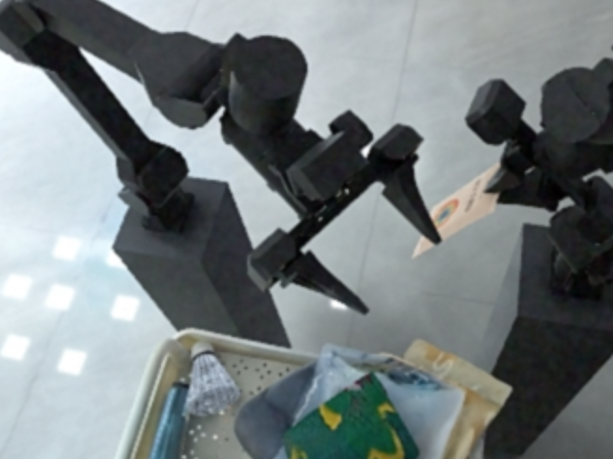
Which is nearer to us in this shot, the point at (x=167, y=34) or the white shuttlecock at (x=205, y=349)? the point at (x=167, y=34)
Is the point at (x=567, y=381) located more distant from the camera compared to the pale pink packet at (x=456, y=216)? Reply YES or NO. YES
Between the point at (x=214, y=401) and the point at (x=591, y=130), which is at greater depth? the point at (x=214, y=401)
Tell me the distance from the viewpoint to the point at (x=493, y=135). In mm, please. 601 mm
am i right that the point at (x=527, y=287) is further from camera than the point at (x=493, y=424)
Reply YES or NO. NO
